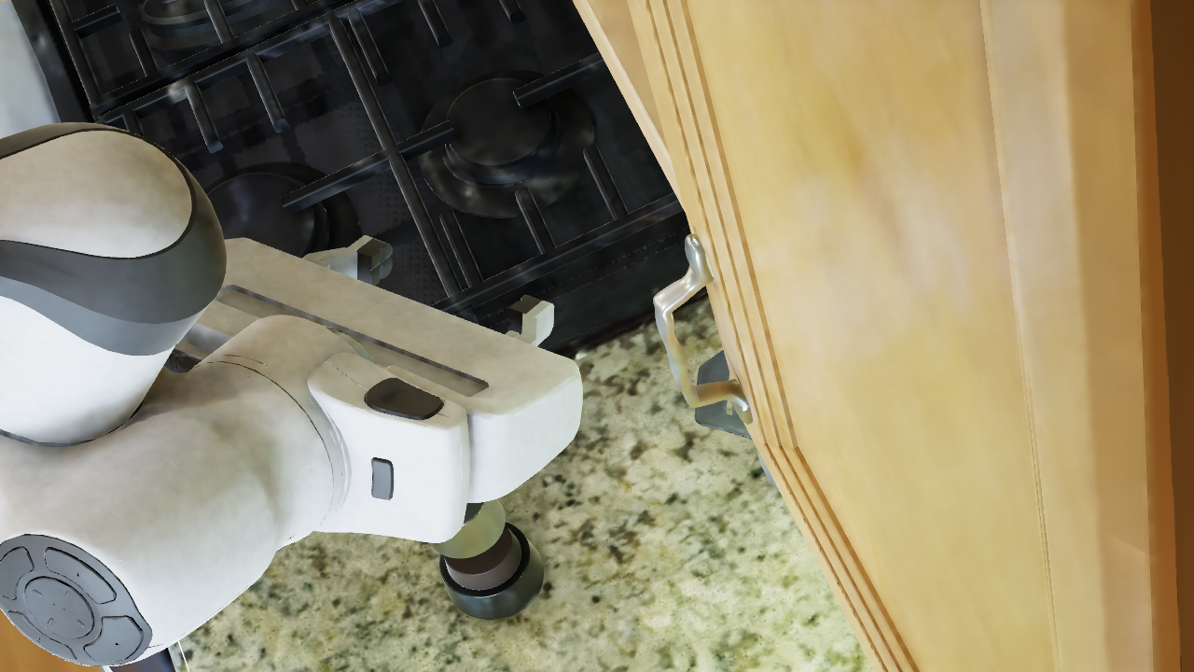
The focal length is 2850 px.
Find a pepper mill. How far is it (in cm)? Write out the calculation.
Location: (474, 579)
Edge pixels: (447, 593), (535, 548)
Size in pixels = √((535 - 447)² + (593 - 548)²) = 99 px
True size ≈ 5.8 cm
Distance = focal length × true size / size in pixels = 2850 × 5.8 / 99 = 167.0 cm
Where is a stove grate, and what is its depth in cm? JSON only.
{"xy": [388, 158], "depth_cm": 183.6}
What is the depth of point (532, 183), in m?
1.85
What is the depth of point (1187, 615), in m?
0.58
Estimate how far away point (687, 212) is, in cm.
100.8
